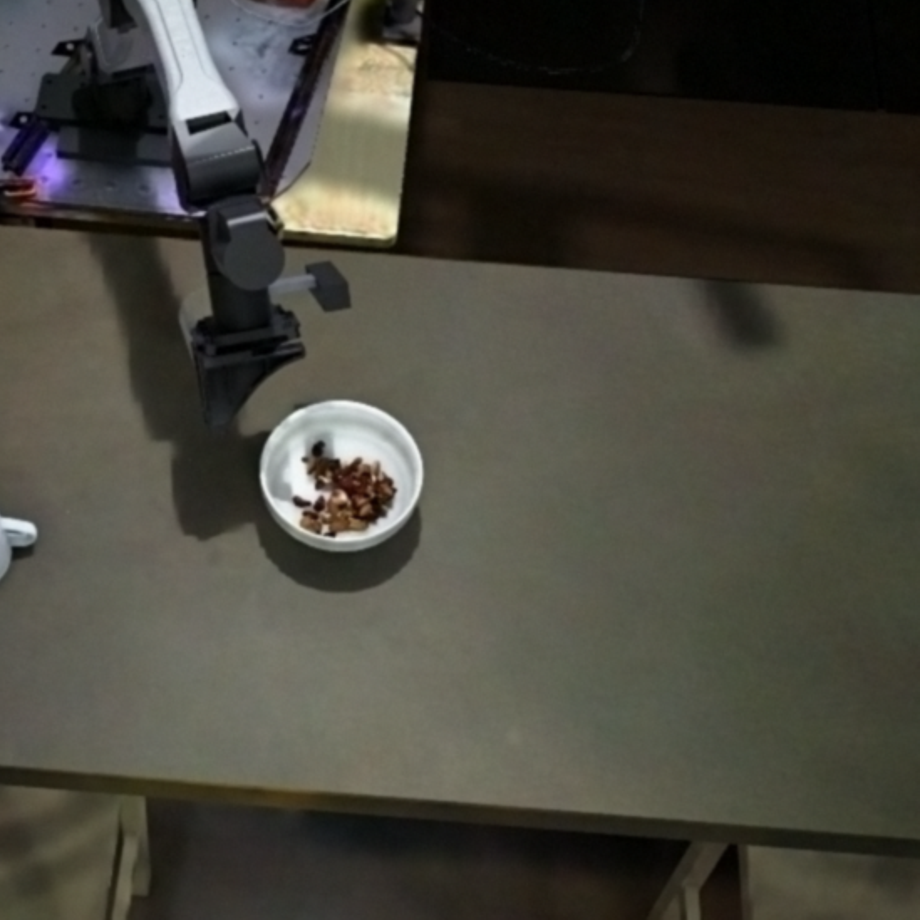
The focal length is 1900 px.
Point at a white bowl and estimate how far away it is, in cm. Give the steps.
Pixel: (344, 439)
Opposite edges: (259, 475), (422, 475)
Size in pixels = 422 - 259 = 163 px
Real size ≈ 16.2 cm
Depth = focal length * real size / size in pixels = 1900 * 16.2 / 163 = 188.8 cm
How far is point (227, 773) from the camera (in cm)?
179.2
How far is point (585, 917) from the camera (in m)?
2.658
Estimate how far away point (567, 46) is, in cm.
350.7
